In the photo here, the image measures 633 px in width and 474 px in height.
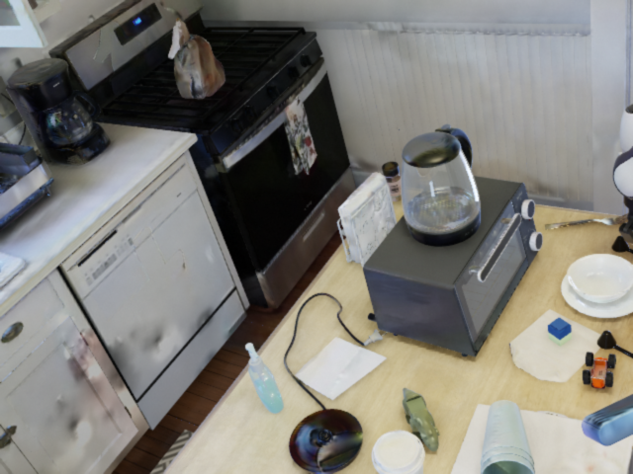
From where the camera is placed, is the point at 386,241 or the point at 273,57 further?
the point at 273,57

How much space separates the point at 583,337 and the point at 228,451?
2.450 feet

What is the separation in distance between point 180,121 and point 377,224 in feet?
3.762

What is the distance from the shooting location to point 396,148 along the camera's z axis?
3359 millimetres

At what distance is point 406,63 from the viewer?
3.038 metres

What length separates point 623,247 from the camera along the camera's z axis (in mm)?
1683

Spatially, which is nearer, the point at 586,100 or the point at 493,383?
the point at 493,383

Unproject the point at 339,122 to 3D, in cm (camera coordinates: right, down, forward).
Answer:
(10.2, -50.3, 333.3)

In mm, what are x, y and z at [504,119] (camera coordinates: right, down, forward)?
(739, -460, 2968)

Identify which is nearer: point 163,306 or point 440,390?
point 440,390

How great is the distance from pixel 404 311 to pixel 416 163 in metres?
0.315

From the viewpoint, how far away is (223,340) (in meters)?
3.012

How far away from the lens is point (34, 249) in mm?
2269

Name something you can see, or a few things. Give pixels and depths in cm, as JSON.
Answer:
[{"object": "pale blue-green cups", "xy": [507, 440], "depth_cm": 127.6}, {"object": "metal fork", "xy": [614, 221], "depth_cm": 176.9}, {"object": "white bowl", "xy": [593, 283], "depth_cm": 162.5}, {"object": "glass electric kettle", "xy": [442, 174], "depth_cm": 143.6}, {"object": "coffee maker", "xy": [36, 85], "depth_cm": 247.6}, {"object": "black toaster oven", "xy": [467, 296], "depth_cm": 147.1}]

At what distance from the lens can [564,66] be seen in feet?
8.854

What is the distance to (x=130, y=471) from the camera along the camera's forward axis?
2.687 metres

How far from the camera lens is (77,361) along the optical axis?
2407 mm

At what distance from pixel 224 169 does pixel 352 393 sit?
1364mm
